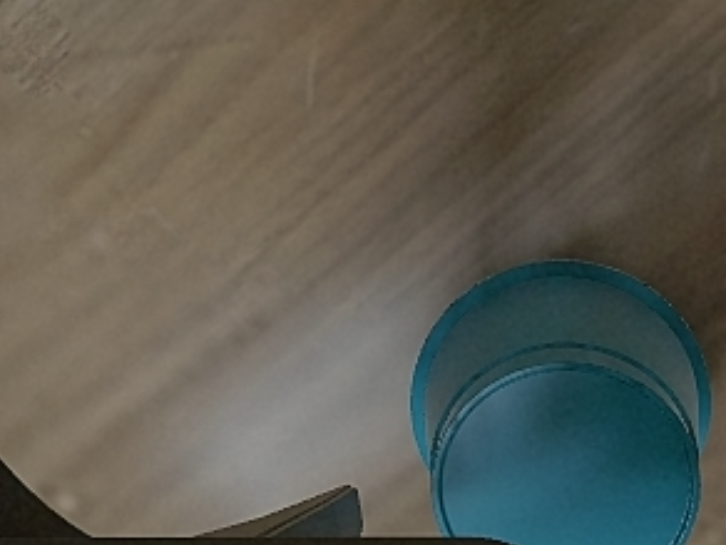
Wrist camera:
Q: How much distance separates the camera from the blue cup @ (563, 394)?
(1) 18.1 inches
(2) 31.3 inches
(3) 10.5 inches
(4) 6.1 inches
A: 4
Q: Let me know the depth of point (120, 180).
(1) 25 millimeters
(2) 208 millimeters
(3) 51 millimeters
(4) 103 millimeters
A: 2
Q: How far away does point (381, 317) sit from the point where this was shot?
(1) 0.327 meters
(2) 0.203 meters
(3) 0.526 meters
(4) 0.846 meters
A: 2
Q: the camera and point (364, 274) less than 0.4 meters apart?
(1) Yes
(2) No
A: 1
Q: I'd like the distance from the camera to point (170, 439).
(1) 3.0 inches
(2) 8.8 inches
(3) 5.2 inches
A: 2
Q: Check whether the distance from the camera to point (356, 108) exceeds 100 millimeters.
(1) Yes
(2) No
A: 1
